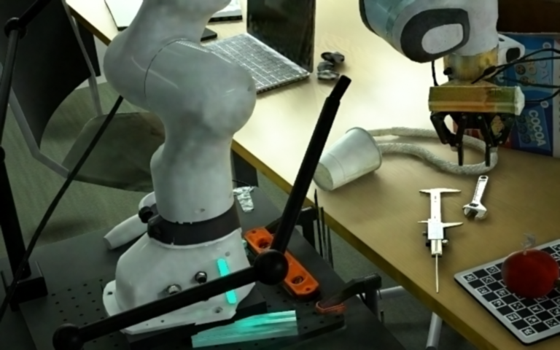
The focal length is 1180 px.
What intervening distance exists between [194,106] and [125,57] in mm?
149

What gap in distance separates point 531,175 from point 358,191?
30.5 centimetres

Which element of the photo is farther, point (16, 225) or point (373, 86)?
point (373, 86)

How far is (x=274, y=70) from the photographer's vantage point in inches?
101.00

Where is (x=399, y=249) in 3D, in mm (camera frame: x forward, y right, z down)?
(1911, 192, 119)

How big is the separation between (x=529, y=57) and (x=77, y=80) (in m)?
1.45

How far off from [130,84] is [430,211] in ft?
2.13

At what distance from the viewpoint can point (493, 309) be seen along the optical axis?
173.0 centimetres

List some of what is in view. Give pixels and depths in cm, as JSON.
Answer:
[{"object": "silver wrench", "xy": [479, 210], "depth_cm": 196.9}, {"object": "white cup", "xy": [354, 162], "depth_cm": 208.1}, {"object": "white rope", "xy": [440, 164], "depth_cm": 211.8}, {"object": "radish", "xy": [537, 279], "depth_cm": 171.2}, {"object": "silver caliper", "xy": [438, 235], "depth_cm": 190.6}]

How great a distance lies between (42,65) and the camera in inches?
117.75

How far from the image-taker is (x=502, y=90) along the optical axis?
5.915 feet

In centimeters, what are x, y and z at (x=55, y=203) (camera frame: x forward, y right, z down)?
(167.3, -31.7, 4.1)

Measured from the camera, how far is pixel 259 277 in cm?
129.1

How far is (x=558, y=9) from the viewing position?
2161 mm

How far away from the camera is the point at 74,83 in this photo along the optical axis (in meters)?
3.12

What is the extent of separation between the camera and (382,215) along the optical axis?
200.8cm

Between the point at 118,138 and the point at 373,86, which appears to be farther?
the point at 118,138

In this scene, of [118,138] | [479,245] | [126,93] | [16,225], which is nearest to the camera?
[126,93]
